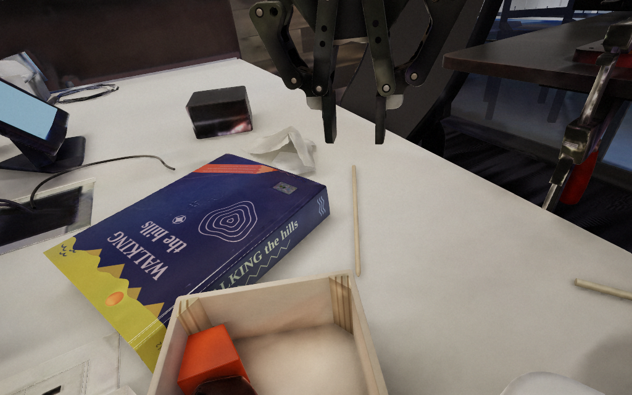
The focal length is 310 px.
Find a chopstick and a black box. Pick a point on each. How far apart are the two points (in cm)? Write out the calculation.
Chopstick: pixel (357, 265), depth: about 31.0 cm
Black box: pixel (233, 111), depth: about 62.2 cm
Gap in the image plane: about 31.9 cm
Depth gap = 62.2 - 31.0 = 31.2 cm
Straight-line distance = sqrt(gap in the image plane^2 + depth gap^2) = sqrt(31.9^2 + 31.2^2) = 44.6 cm
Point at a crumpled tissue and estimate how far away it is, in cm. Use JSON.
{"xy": [282, 160], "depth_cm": 52.6}
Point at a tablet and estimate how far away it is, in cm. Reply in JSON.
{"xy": [20, 116], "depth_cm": 53.1}
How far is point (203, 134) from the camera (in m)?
0.637
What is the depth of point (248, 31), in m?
1.647
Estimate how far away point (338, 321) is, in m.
0.255
